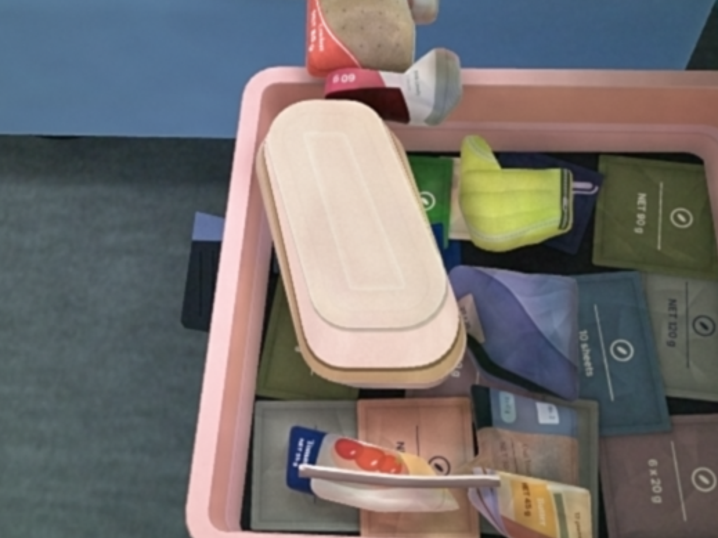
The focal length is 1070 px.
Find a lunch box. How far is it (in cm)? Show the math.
Position in the image: (365, 201)
Edges: (322, 99), (394, 388)
Span in pixels = √((394 − 322)² + (388 − 99)²) = 298 px
Real span ≈ 15.1 cm
Distance = focal length × real span / span in pixels = 1070 × 15.1 / 298 = 54.2 cm
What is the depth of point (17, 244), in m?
1.090
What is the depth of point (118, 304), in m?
1.049
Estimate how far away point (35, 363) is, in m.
1.032
